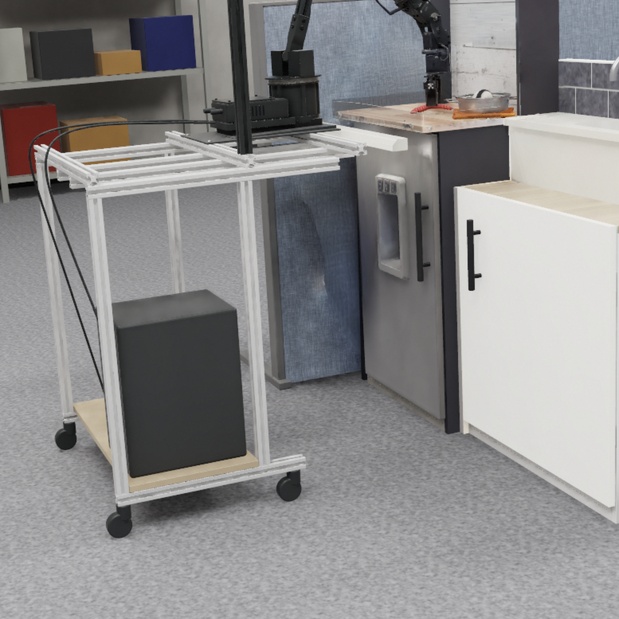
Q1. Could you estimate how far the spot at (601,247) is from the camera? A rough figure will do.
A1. about 1.8 metres

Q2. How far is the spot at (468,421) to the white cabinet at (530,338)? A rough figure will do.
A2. about 0.3 metres

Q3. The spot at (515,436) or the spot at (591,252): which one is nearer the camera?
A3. the spot at (591,252)

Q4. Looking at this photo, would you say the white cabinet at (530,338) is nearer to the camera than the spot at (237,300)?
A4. yes

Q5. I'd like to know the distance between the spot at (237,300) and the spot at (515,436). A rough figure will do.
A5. about 1.4 metres

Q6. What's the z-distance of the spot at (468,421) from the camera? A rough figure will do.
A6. about 2.3 metres

